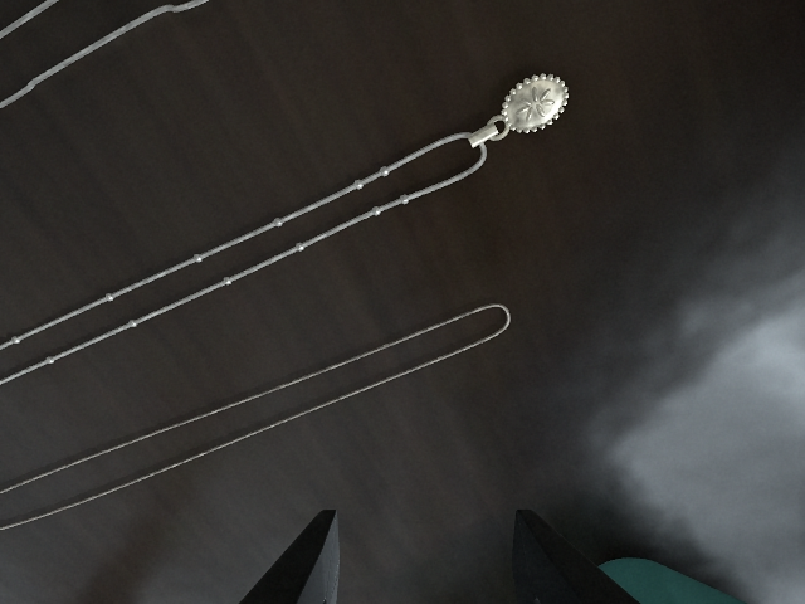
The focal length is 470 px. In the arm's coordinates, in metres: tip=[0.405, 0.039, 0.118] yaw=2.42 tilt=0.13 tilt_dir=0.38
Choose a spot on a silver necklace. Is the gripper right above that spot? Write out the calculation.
Silver necklace: at (98, 44)
Where the gripper would land: (428, 367)
Error right in the image ≈ -0.081 m
Error up in the image ≈ 0.090 m
Image right, in the arm's axes = (cos(yaw), sin(yaw)) = (cos(2.42), sin(2.42)) = (-0.751, 0.661)
Image up, in the arm's axes = (-sin(yaw), cos(yaw)) = (-0.661, -0.751)
Move = error right * image right + error up * image up = -0.081 * (-0.751, 0.661) + 0.090 * (-0.661, -0.751) = (0.001, -0.121) m
Goal = tip + move = (0.405, 0.039) + (0.001, -0.121) = (0.406, -0.082) m
Distance to move = sqrt(0.001^2 + (-0.121)^2) = 0.121 m
Lined up (within 0.02 m)? 0.121 >= 0.02, so no
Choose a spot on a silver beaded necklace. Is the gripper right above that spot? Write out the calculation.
Silver beaded necklace: at (541, 93)
Where the gripper would land: (428, 367)
Error right in the image ≈ 0.024 m
Error up in the image ≈ 0.079 m
Image right, in the arm's axes = (cos(yaw), sin(yaw)) = (cos(2.42), sin(2.42)) = (-0.751, 0.661)
Image up, in the arm's axes = (-sin(yaw), cos(yaw)) = (-0.661, -0.751)
Move = error right * image right + error up * image up = 0.024 * (-0.751, 0.661) + 0.079 * (-0.661, -0.751) = (-0.070, -0.043) m
Goal = tip + move = (0.405, 0.039) + (-0.070, -0.043) = (0.335, -0.004) m
Distance to move = sqrt((-0.070)^2 + (-0.043)^2) = 0.082 m
Lined up (within 0.02 m)? 0.082 >= 0.02, so no
